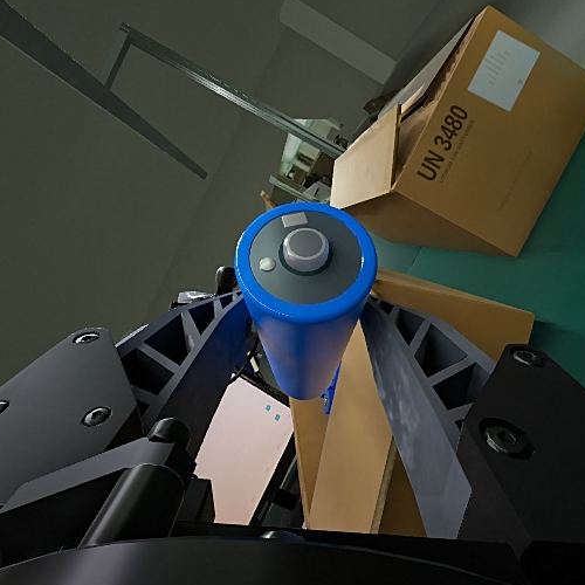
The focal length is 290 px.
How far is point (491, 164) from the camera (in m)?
0.433
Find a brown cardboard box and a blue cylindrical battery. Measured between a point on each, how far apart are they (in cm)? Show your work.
Brown cardboard box: at (472, 177), depth ≈ 43.2 cm
Blue cylindrical battery: at (288, 273), depth ≈ 7.7 cm
Difference in the image plane ≈ 28.7 cm
Depth difference = 43.2 - 7.7 = 35.5 cm
Distance = sqrt(difference in the image plane^2 + depth difference^2) = sqrt(28.7^2 + 35.5^2) = 45.7 cm
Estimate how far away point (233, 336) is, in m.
0.088
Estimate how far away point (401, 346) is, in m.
0.068
